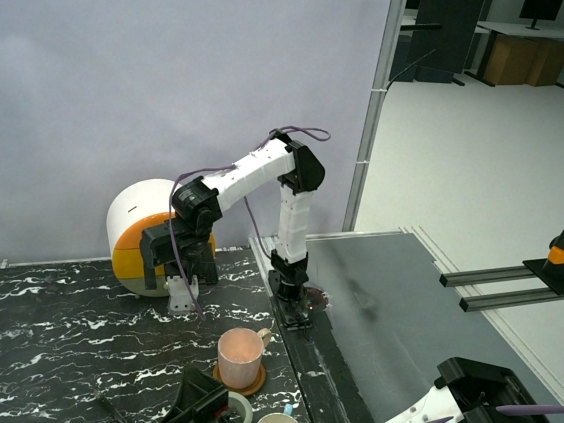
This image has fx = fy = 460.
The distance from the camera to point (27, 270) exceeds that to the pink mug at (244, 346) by 0.6 feet.
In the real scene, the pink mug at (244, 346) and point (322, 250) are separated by 1.6 feet, point to point.
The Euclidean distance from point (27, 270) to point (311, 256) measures 2.5 feet.
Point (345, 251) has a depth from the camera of 4.6 feet.
